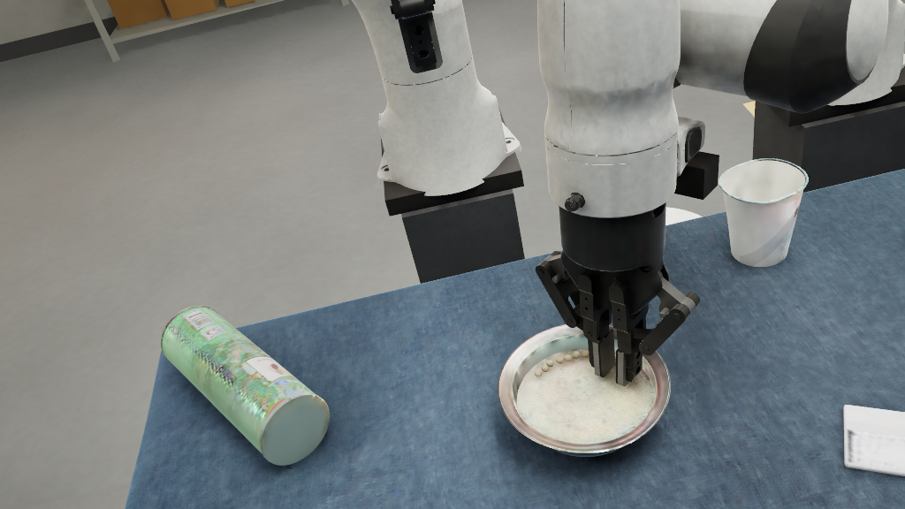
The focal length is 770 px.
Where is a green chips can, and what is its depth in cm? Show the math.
Pixel: (233, 392)
Endpoints: (206, 397), (253, 343)
Span in pixels = √((253 - 206)² + (397 - 343)²) = 72 px
Real span ≈ 6.3 cm
Depth = focal length × real span / span in pixels = 770 × 6.3 / 72 = 67.4 cm
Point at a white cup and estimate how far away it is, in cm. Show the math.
Pixel: (765, 239)
Endpoints: (739, 262), (770, 158)
Span in pixels = √((770 - 739)² + (262 - 158)²) = 109 px
Real span ≈ 10.4 cm
Depth = focal length × real span / span in pixels = 770 × 10.4 / 109 = 73.5 cm
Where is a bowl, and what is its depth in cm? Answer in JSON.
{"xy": [657, 370], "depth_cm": 62.2}
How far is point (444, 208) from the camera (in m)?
0.945
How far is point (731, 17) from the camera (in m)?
0.468
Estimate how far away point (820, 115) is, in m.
0.935
